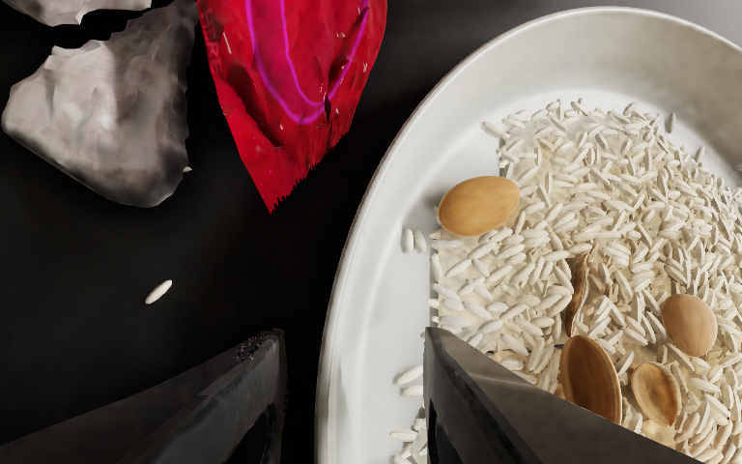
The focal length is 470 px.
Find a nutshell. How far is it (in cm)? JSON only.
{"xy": [478, 215], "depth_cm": 10.0}
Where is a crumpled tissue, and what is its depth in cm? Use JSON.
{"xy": [111, 103], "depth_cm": 7.8}
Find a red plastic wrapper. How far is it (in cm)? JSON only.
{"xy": [286, 115], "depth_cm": 7.4}
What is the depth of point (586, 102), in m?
0.131
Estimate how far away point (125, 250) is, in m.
0.086
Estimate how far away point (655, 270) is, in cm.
11.6
